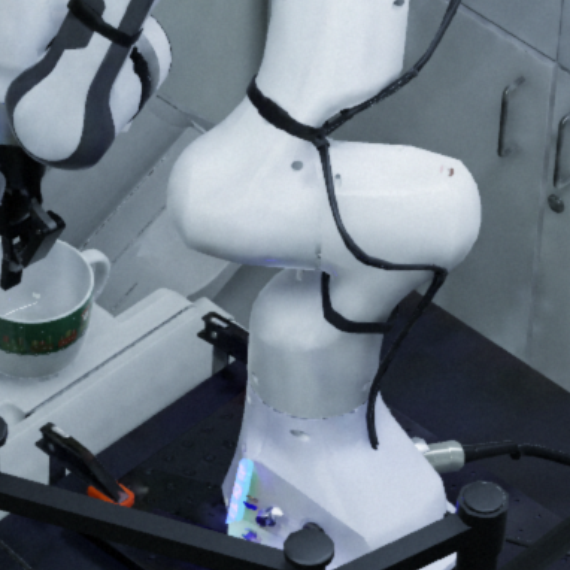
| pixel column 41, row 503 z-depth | 3.39 m |
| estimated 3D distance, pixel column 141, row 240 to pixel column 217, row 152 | 0.82 m |
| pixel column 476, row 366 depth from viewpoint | 4.26 m |
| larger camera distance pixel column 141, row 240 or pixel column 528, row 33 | pixel column 528, row 33 |
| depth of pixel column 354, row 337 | 3.87 m |
